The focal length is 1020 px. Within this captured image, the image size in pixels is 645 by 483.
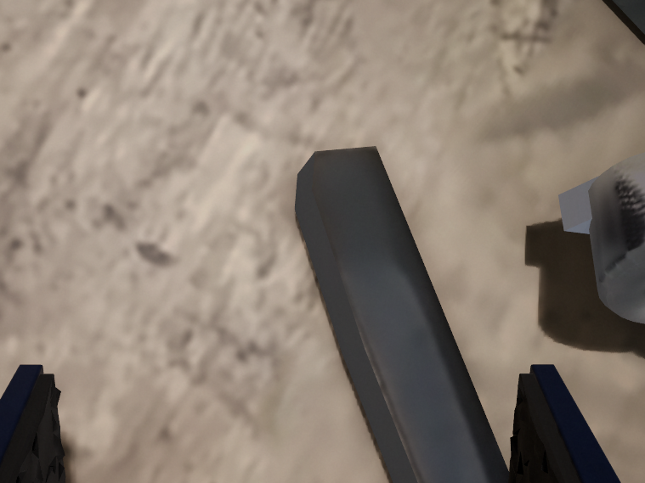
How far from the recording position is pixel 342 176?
0.22 meters

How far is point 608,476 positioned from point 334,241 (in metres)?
0.09

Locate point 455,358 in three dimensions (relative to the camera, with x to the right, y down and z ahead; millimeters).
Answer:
(28, 25, 219)

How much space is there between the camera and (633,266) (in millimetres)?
204

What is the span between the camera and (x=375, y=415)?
22.8cm

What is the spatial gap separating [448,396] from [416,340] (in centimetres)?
1.4

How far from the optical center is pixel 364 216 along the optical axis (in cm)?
22.0

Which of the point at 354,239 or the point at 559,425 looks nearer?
the point at 559,425

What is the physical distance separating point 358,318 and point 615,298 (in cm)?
5.4

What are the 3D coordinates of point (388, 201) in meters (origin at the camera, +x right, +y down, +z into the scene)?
(0.014, -0.009, 0.222)

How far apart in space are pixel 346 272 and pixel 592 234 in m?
0.05

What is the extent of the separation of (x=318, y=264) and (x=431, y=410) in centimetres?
4.2

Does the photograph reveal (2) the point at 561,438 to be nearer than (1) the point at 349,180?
Yes

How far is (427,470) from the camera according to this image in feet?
0.70

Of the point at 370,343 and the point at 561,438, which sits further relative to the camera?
the point at 370,343

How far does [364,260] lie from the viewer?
0.22m

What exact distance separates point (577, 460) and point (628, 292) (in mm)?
81

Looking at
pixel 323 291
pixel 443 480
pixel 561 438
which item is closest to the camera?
pixel 561 438

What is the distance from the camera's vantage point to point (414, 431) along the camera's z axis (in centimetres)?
21.5

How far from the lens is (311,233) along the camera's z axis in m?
0.23

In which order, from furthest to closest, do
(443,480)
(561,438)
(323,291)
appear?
(323,291) > (443,480) > (561,438)

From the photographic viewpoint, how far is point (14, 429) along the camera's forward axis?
0.473 ft

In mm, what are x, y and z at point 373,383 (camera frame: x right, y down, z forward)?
(11, 30, 219)
